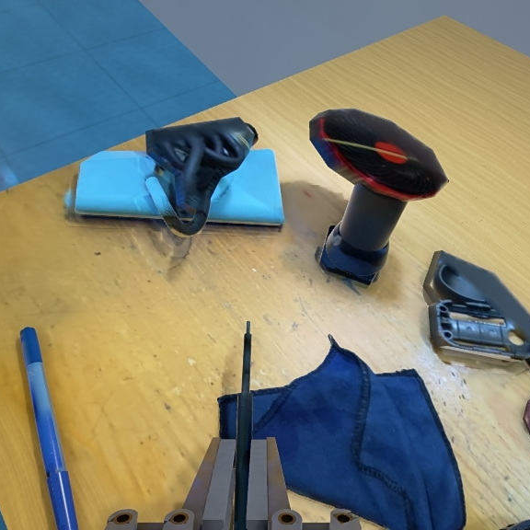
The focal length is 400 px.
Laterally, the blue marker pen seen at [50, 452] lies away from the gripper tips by 108 mm left.
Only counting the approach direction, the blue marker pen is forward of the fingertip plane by 23 mm.
